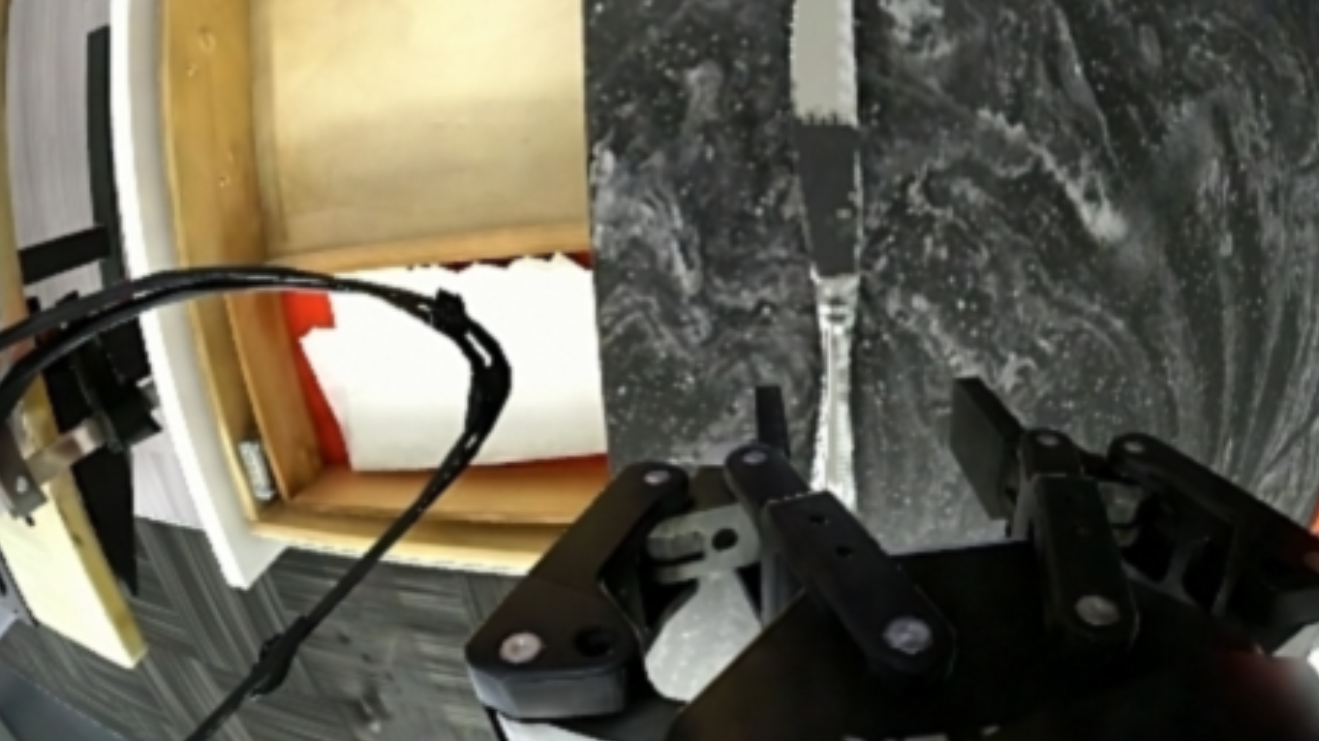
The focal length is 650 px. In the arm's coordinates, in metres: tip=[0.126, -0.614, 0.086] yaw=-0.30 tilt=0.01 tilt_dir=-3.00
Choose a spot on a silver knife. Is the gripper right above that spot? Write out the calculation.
Silver knife: pixel (841, 210)
Where the gripper would land: (847, 365)
Gap right in the picture ~ -0.001 m
Gap up in the picture ~ 0.049 m
Picture right, in the arm's axes = (cos(yaw), sin(yaw)) = (cos(-0.30), sin(-0.30)) = (0.955, -0.296)
Picture up, in the arm's axes = (-sin(yaw), cos(yaw)) = (0.296, 0.955)
Move = gap right * picture right + gap up * picture up = -0.001 * (0.955, -0.296) + 0.049 * (0.296, 0.955) = (0.014, 0.047) m
Target = tip + move = (0.126, -0.614) + (0.014, 0.047) = (0.140, -0.567) m
Distance to move = sqrt(0.014**2 + 0.047**2) = 0.049 m
Lined up (within 0.02 m)? 0.049 >= 0.02, so no
